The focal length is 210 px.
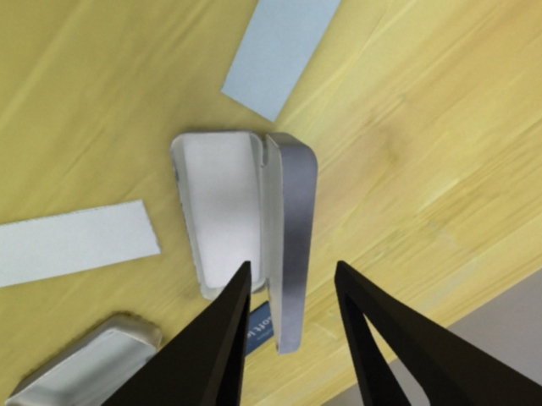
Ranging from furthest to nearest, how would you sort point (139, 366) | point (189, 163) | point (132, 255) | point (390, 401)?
point (139, 366), point (132, 255), point (189, 163), point (390, 401)

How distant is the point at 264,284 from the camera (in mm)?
209

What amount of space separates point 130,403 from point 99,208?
0.543 ft

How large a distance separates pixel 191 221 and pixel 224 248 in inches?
1.64

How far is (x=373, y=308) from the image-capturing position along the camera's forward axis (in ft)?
0.228

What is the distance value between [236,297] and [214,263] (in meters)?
0.136

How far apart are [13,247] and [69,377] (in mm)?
186

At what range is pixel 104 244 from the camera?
6.75 inches

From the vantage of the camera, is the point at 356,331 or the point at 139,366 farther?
the point at 139,366

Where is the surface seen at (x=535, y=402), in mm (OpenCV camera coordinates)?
(47, 36, 37)

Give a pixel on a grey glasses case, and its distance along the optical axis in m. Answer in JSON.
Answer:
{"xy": [278, 200], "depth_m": 0.163}

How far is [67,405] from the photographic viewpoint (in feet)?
0.785

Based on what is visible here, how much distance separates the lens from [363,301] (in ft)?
0.250

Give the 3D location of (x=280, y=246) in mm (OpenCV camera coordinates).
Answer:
(8, 39, 184)

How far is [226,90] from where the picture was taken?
0.456 feet

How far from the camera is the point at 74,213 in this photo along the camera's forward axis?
156mm

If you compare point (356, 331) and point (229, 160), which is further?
point (229, 160)

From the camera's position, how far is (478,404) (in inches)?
1.45
